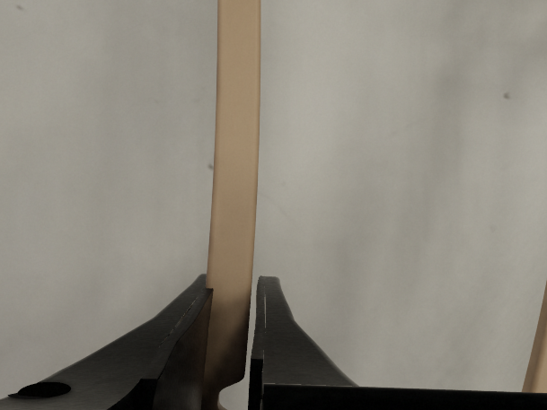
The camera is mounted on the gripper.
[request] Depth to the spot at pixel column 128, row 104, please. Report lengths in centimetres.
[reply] 21.4
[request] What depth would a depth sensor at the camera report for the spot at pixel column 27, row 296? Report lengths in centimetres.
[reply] 20.4
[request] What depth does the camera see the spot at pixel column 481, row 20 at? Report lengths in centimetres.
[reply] 22.9
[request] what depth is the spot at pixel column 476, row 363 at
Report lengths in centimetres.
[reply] 21.5
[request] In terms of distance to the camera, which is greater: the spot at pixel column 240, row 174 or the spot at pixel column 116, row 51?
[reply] spot at pixel column 116, row 51
